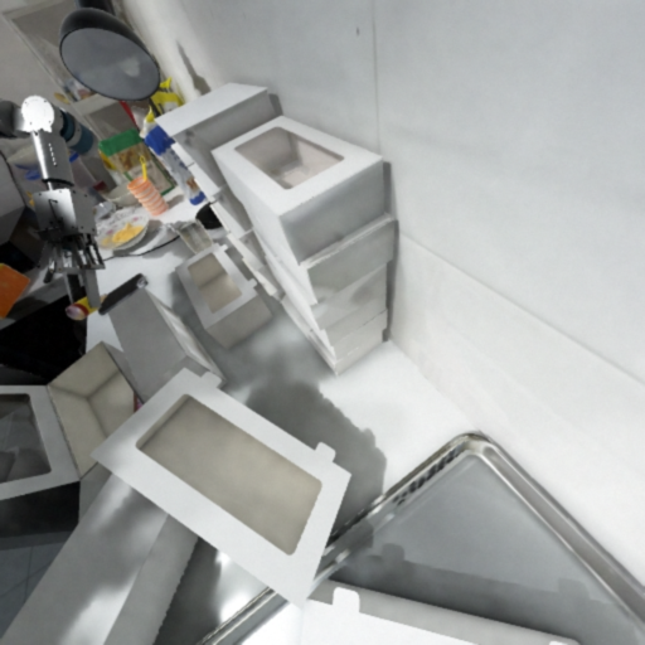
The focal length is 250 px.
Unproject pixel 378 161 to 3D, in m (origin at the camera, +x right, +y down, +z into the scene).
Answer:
(0.048, -0.137, 0.216)

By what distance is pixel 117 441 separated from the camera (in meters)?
0.269

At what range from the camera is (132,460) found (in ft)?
0.860

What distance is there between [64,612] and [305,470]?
28.7 cm

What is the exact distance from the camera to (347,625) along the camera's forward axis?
0.756 ft

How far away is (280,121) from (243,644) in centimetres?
62.9

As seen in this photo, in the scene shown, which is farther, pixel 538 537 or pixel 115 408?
pixel 115 408

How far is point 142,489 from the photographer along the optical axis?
0.250 metres

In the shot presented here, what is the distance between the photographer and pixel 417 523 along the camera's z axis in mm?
320

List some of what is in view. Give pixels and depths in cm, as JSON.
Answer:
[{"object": "white window box", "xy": [262, 518], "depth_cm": 26.4}, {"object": "black desk lamp", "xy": [119, 63], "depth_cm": 55.4}]

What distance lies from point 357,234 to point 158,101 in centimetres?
113.8

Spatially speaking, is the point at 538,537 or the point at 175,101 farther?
the point at 175,101

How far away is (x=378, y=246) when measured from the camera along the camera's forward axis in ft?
0.882

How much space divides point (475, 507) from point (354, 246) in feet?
1.155

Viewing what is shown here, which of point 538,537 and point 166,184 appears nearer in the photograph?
point 538,537

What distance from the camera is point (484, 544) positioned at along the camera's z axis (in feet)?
0.974

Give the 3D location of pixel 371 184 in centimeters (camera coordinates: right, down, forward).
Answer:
(4.4, -12.4, 22.7)

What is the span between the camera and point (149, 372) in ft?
1.338
